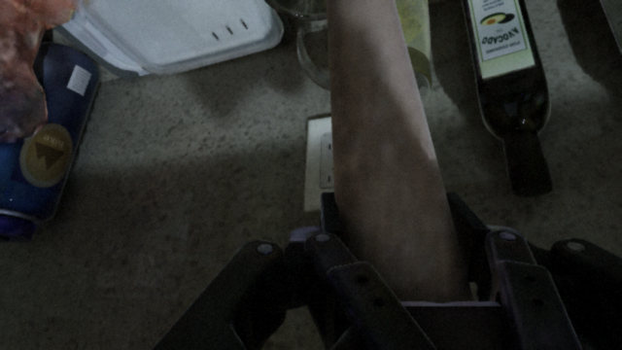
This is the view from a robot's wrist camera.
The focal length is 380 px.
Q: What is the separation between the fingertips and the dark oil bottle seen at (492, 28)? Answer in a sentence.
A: I'd put it at 10.6 in.
